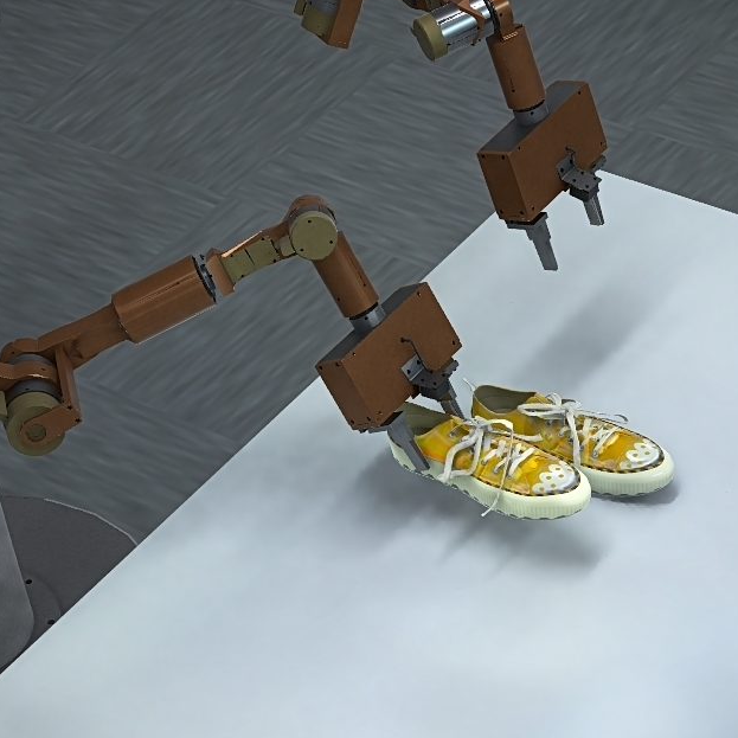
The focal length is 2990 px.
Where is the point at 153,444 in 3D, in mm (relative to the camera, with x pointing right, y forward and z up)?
(-331, 4593, -116)

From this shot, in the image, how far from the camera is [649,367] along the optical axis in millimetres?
3396

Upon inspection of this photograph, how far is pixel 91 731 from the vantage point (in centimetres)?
303.3

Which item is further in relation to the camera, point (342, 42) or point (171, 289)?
point (342, 42)

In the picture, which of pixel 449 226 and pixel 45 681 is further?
pixel 449 226

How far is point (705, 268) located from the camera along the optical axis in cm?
353.0

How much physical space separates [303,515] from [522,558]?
25.4cm

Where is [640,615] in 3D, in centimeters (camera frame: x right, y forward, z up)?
(27.9, 308.3, -25.4)

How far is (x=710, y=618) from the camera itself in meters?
3.068

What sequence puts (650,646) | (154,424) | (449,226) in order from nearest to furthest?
(650,646)
(154,424)
(449,226)

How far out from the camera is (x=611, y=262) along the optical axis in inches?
140.06

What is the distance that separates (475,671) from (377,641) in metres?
0.114

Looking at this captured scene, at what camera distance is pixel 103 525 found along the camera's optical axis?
3941mm

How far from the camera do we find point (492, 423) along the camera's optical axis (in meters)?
3.281

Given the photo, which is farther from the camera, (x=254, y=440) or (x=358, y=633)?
(x=254, y=440)

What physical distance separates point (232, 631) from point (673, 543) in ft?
1.556

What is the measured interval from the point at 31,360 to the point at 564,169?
23.88 inches

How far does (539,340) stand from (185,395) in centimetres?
131.9

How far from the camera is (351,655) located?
3.080m

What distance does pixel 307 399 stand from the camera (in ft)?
11.202

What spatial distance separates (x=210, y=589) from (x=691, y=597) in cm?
50.9

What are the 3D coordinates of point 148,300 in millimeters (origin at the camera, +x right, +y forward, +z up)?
(-226, 3068, 71)

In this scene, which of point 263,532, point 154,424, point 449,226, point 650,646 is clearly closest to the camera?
point 650,646
